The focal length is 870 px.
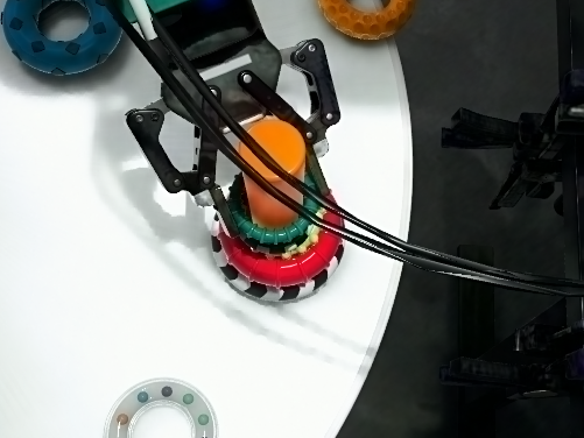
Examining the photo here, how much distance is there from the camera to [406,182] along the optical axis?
2.369 ft

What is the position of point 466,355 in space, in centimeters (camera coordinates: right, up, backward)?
(33.9, -26.6, -165.7)

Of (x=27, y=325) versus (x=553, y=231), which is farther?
(x=553, y=231)

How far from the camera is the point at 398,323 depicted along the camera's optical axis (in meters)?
1.771

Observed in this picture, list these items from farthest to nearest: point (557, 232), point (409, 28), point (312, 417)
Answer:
1. point (409, 28)
2. point (557, 232)
3. point (312, 417)

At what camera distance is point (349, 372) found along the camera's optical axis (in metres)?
0.670

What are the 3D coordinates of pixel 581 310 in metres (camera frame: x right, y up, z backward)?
(0.242, -0.077, -0.711)

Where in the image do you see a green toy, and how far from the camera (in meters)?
[295,227], 0.598 meters

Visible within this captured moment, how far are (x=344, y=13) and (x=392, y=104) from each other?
8.8 centimetres

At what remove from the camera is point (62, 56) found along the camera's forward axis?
28.38 inches

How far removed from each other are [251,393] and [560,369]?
26.1 centimetres

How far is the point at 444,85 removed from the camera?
6.386 feet

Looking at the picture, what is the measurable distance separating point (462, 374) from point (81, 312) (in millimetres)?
316

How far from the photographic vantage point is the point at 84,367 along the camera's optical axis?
0.668 m

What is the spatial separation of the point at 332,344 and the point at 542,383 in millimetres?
197

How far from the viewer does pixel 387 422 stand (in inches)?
67.21

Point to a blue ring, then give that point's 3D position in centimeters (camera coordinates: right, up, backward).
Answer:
[105,26], at (-15.3, 15.9, -73.0)

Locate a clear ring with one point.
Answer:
(156, 395)

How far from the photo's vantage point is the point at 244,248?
0.646 meters

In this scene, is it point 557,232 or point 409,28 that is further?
point 409,28
